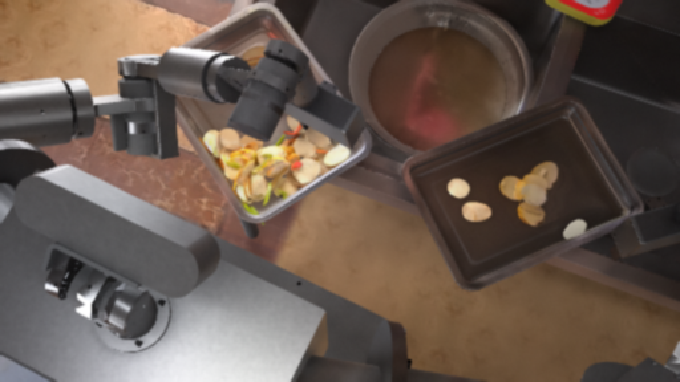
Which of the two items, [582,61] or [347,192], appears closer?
[582,61]

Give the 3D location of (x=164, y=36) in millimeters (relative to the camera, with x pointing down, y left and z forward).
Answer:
(-467, 531, 2399)

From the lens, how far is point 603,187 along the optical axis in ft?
4.481

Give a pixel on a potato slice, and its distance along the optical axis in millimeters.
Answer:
(551, 173), 1368 millimeters

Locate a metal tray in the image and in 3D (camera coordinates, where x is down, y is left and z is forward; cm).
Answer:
(511, 142), at (-8.5, -30.1, 139.2)

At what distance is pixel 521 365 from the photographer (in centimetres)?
212.1

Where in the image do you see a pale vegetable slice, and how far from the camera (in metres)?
(259, 159), 1.346 metres

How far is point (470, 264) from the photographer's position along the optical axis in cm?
131.1

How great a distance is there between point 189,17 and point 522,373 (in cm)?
141.7

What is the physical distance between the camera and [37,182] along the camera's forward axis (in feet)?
1.977

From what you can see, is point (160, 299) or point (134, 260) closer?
point (134, 260)

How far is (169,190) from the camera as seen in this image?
2.250 meters

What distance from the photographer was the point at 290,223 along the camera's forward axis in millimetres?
2226

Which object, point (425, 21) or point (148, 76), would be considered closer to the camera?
point (148, 76)

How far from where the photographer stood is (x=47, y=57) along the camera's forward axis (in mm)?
2376

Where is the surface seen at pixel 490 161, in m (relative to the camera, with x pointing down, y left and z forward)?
(-0.052, -0.261, 1.376)

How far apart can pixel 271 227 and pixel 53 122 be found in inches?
44.88

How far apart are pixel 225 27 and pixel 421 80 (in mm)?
453

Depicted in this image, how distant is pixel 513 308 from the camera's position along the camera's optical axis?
2.168m

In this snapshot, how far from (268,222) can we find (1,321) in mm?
1484
